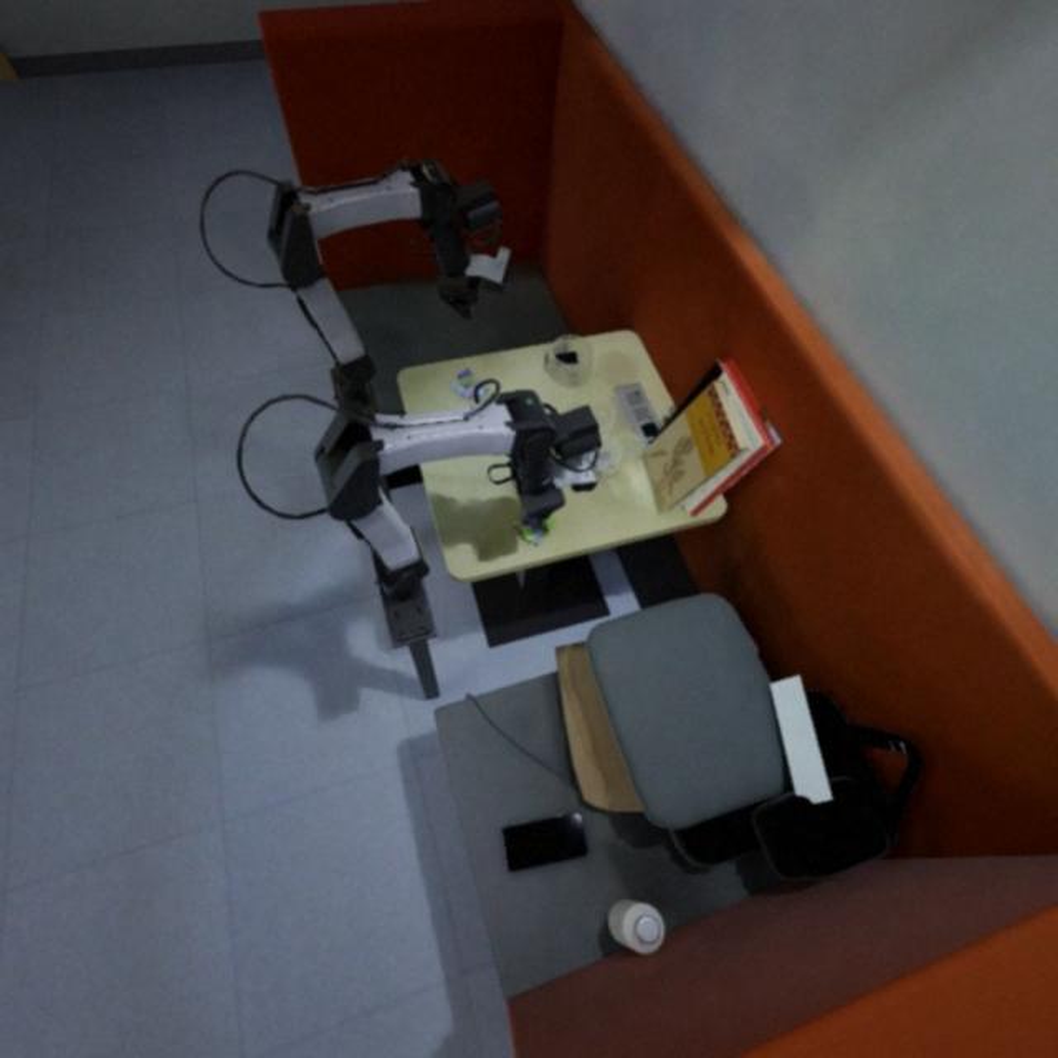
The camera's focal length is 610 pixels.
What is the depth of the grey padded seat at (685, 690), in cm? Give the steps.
Real size ~ 38.9 cm
Opposite edges: (655, 605), (728, 811)
Size in pixels = sqrt((728 - 655)**2 + (811 - 605)**2) = 219 px
Depth = focal length * real size / size in pixels = 610 * 38.9 / 219 = 108.4 cm
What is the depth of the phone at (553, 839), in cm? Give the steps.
Real size ~ 16.2 cm
Opposite edges: (504, 850), (585, 833)
Size in pixels = sqrt((585 - 504)**2 + (850 - 833)**2) = 83 px
Depth = focal length * real size / size in pixels = 610 * 16.2 / 83 = 119.1 cm
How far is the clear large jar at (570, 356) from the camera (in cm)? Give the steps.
Real size ~ 12.2 cm
Opposite edges: (565, 385), (575, 335)
Size in pixels = sqrt((575 - 565)**2 + (385 - 335)**2) = 51 px
Depth = focal length * real size / size in pixels = 610 * 12.2 / 51 = 145.9 cm
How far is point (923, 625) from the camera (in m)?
0.87
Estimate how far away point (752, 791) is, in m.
1.07
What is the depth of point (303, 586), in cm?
191.4
